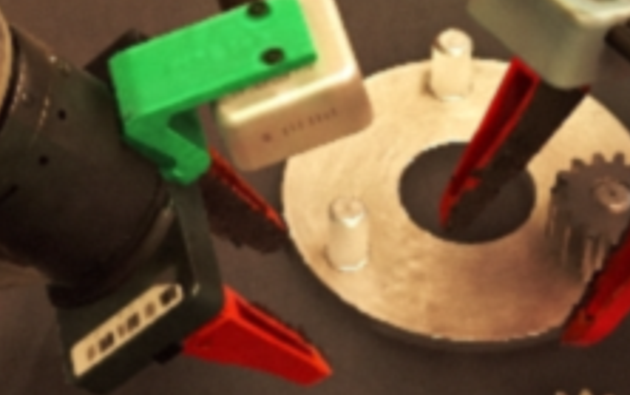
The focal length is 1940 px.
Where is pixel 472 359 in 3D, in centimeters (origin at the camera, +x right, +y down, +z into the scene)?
(5.5, 5.7, 68.7)

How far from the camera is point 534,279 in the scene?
2.294 feet

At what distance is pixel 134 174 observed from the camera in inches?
21.14

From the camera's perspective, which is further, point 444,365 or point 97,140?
point 444,365

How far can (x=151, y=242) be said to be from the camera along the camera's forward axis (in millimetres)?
541

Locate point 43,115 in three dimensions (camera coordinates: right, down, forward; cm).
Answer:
(-7.2, -2.2, 51.3)

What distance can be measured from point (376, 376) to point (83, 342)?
0.535 ft

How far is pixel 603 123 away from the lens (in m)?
0.748

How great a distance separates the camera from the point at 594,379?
681mm

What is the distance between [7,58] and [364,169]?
0.826 feet

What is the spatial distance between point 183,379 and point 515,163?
0.143 m

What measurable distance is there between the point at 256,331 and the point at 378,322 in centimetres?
12.5

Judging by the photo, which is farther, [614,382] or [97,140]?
[614,382]

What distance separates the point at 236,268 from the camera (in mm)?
713

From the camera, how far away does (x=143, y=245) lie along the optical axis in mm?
542

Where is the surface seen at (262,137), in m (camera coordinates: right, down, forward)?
(-0.014, -0.016, 0.533)

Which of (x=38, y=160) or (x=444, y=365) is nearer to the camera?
(x=38, y=160)

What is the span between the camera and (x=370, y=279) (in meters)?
0.699

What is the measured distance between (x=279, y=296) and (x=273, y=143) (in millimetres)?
177

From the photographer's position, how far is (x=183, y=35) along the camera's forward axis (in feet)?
1.771

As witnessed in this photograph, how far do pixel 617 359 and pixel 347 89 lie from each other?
0.206m
